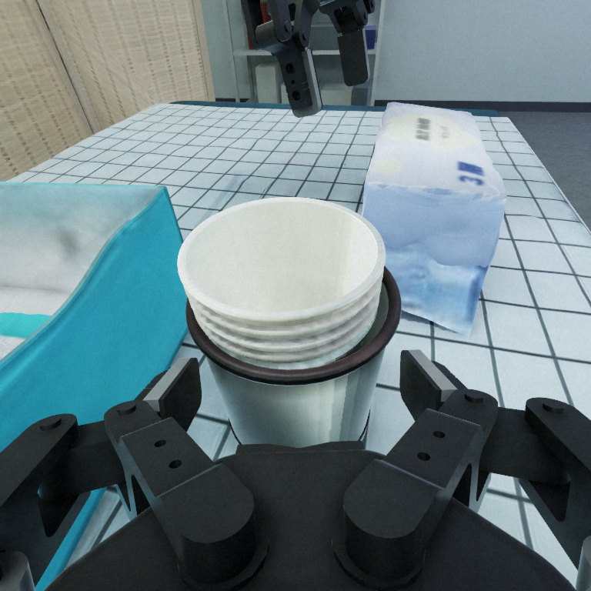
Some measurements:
need to line up on the point at (x=111, y=385), how much each way
Answer: left 9.3 cm and down 1.5 cm
need to line up on the point at (x=241, y=216), how much each way
Answer: left 2.5 cm and up 6.6 cm
need to line up on the point at (x=325, y=225), how much each way
Answer: right 1.1 cm and up 6.2 cm
Given the gripper's current pointing direction, how far ahead of the fingertips is the point at (x=111, y=385)?
Answer: 1.4 cm
